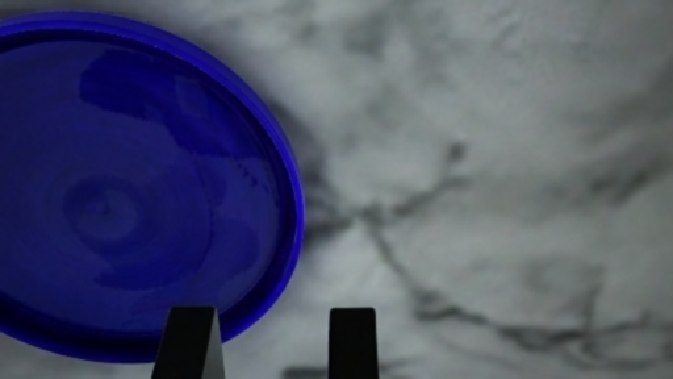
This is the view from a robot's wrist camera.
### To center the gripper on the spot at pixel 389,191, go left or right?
Right

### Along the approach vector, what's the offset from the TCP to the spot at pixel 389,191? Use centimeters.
5.0 cm

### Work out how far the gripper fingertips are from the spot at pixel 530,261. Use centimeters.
7.8 cm

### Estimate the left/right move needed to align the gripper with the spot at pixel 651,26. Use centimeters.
7.1 cm right

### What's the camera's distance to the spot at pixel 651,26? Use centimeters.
14.6 cm

